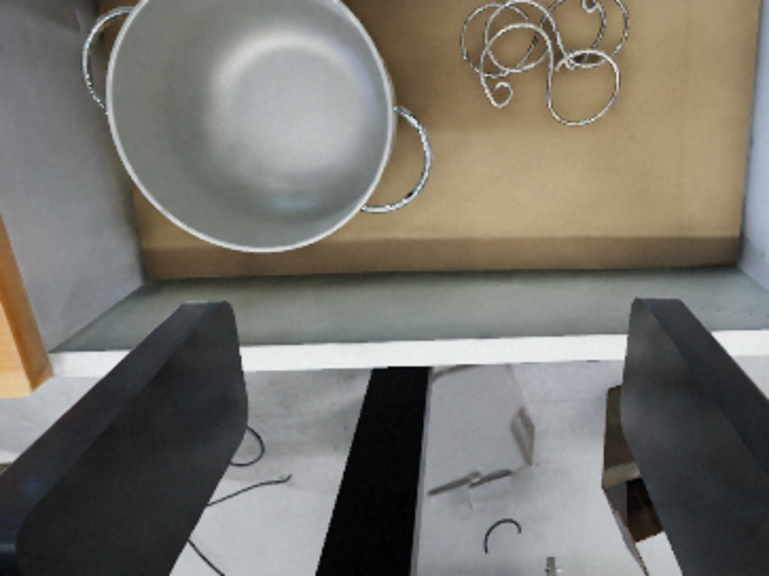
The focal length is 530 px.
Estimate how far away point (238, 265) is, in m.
0.295
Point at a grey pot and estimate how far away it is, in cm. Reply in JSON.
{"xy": [284, 147], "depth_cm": 27.9}
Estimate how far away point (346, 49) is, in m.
0.264
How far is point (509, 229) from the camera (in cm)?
28.7
